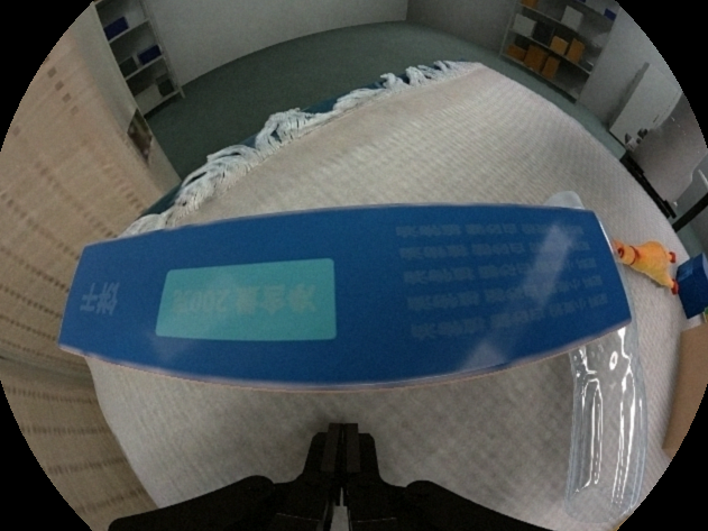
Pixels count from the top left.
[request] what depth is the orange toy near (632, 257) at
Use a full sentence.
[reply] The distance between the lens and the orange toy near (632, 257) is 15.0 cm.
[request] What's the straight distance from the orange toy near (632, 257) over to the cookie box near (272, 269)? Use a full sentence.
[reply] The real-world distance between the orange toy near (632, 257) and the cookie box near (272, 269) is approximately 31.6 cm.
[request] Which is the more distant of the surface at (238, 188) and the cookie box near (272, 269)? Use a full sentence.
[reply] Between the surface at (238, 188) and the cookie box near (272, 269), the more distant from the lens is the surface at (238, 188).
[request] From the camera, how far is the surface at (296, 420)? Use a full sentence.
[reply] The camera sees the surface at (296, 420) at a depth of 12.2 cm.
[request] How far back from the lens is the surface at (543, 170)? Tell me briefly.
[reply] The scene depth at the surface at (543, 170) is 21.3 cm.
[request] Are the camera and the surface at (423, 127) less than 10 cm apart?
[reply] No.
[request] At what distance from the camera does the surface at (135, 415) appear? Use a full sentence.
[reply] Measured from the camera, the surface at (135, 415) is 11.2 cm away.
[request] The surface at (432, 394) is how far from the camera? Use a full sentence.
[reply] Measured from the camera, the surface at (432, 394) is 12.9 cm away.
